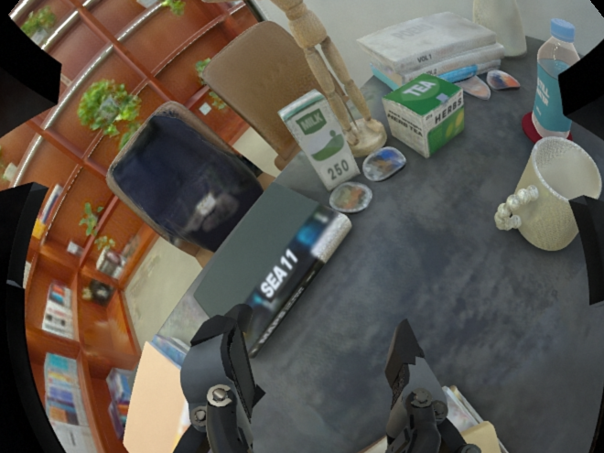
In the hand cam, gripper up or down to aim squarely at the white book at (393, 48)? -> up
In this picture, the white book at (393, 48) is left of the gripper or right? -> right
What's the depth to the cream mug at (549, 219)? [cm] Roughly is fine. Leave out the unit. -> 16
In this image, how far are the gripper's fingertips from the point at (284, 420)? [cm] Roughly is fine. Leave out the unit. -> 20
The cream mug sideways from the fingers: how far? [cm] Roughly is fine. Leave out the unit. Use signs: + is left. -> -21
how far sideways is the point at (175, 413) from the tool tip
[cm] Roughly is fine. Leave out the unit. Count left as positive. -> +18
Gripper needs to go left or right to reach the point at (422, 317)? -> right
Looking through the gripper camera, what's the vertical distance between the gripper's aim line and the cream mug? [cm] Roughly is fine. Leave out the unit. Use signs: + is up. -> +5
